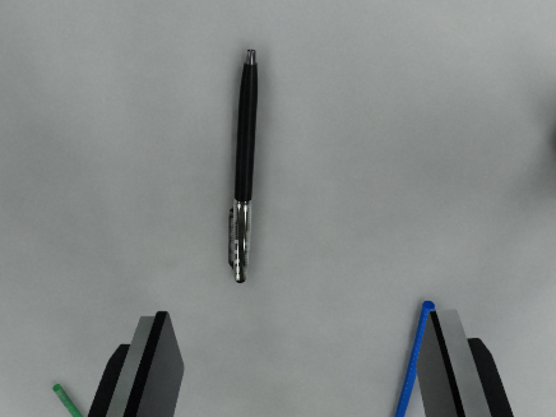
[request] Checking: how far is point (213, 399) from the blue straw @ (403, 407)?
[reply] Approximately 14.8 cm
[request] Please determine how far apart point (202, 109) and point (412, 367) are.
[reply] Approximately 21.9 cm
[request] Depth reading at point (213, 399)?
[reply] Approximately 34.9 cm
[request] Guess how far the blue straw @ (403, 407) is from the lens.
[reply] Approximately 33.1 cm
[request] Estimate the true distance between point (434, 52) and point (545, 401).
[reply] Approximately 31.5 cm
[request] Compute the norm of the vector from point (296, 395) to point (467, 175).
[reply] Approximately 21.0 cm
